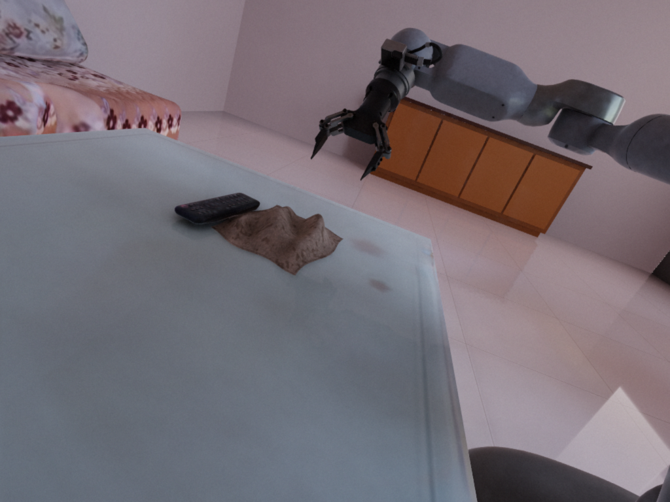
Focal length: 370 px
**Question:** The black remote control near column 237, row 200 — depth? No need to be exact. Answer in a sentence.
**Answer:** The black remote control near column 237, row 200 sits 0.58 m from the camera.

**Question:** Report the depth value at pixel column 89, row 225. No need to be exact. Answer in a sentence.
**Answer:** In camera coordinates, pixel column 89, row 225 has a depth of 0.41 m.

**Question:** For the log: distance between the black remote control near column 237, row 200 and the grey brown cloth near column 281, row 227? No need to be exact. Answer in a sentence.
**Answer:** Taking depth into account, the black remote control near column 237, row 200 and the grey brown cloth near column 281, row 227 are 0.11 m apart.

**Question:** From this vantage point, how far off is the grey brown cloth near column 281, row 227? No need to be exact. Answer in a sentence.
**Answer:** Looking through the camera, the grey brown cloth near column 281, row 227 is about 0.52 m away.

**Question:** If I'm looking through this camera, how far away is pixel column 292, row 297? No need to be exact. Answer in a sentence.
**Answer:** Pixel column 292, row 297 sits 0.42 m from the camera.

**Question:** Check whether pixel column 13, row 327 lies at a greater depth than pixel column 645, row 433.
**Answer:** Nope.

**Question:** From the camera, how far is pixel column 288, row 231? No need to be exact. Answer in a sentence.
**Answer:** Pixel column 288, row 231 appears at a camera distance of 0.53 m.

